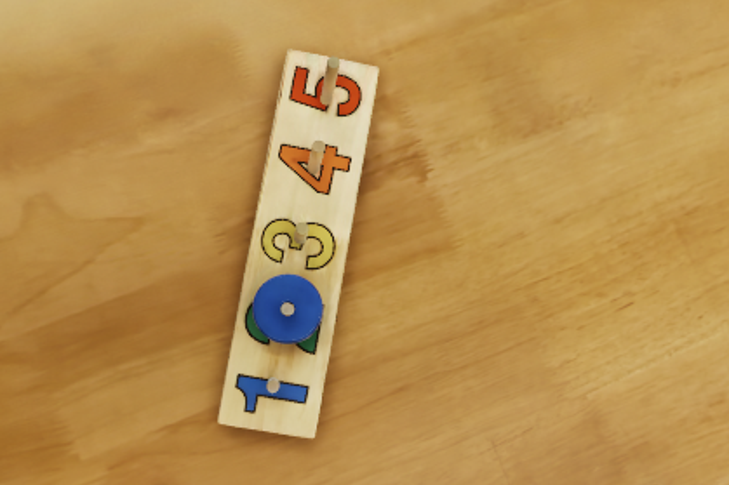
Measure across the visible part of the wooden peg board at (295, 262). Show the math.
True size ~ 20.0 cm
Edges: (265, 430), (333, 55)
Size in the image = sqrt((333 - 265)**2 + (430 - 55)**2) = 381 px
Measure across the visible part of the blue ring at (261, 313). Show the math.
True size ~ 3.8 cm
Edges: (252, 309), (323, 309)
Size in the image = 323 - 252 = 71 px
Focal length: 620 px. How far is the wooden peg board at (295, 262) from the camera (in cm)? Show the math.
Distance from the camera = focal length * true size / size in the image = 620 * 20.0 / 381 = 32.5 cm
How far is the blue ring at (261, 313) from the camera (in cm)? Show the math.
Distance from the camera = focal length * true size / size in the image = 620 * 3.8 / 71 = 33.2 cm
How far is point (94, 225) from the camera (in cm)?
35.1
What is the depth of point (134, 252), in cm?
35.1
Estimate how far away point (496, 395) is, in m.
0.362
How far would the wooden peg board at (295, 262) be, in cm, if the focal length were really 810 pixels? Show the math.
Distance from the camera = focal length * true size / size in the image = 810 * 20.0 / 381 = 42.5 cm
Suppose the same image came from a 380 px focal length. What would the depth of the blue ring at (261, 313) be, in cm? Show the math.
Distance from the camera = focal length * true size / size in the image = 380 * 3.8 / 71 = 20.3 cm
